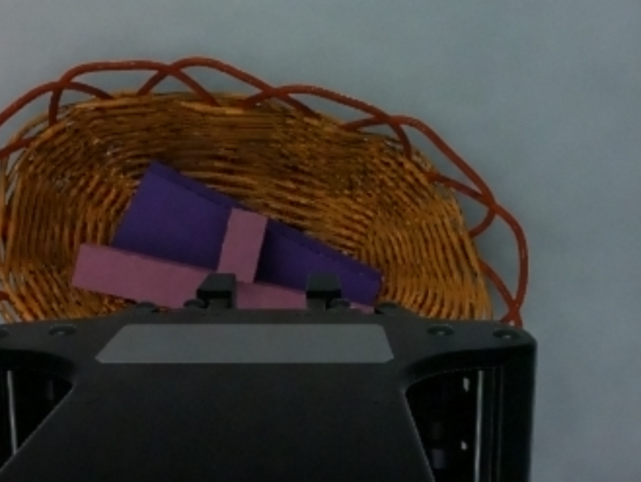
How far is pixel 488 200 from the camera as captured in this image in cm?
23.1

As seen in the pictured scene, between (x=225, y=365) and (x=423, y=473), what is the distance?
3.9 centimetres

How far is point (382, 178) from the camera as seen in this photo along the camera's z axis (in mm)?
254

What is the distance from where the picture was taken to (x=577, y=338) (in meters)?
0.284

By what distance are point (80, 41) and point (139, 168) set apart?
4.8 centimetres

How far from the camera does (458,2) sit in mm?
269

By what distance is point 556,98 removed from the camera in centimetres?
27.5

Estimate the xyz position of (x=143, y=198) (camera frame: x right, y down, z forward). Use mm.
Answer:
(-59, -14, 247)

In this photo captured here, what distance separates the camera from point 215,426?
8.1 cm

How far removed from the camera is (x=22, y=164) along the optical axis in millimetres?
233

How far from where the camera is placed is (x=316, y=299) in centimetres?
16.5

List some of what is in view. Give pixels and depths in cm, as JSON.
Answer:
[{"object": "orange basket", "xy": [390, 194], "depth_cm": 25.8}]

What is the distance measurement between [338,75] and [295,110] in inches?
1.50

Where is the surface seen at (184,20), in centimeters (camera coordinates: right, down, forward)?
(-4.8, -7.7, 26.0)
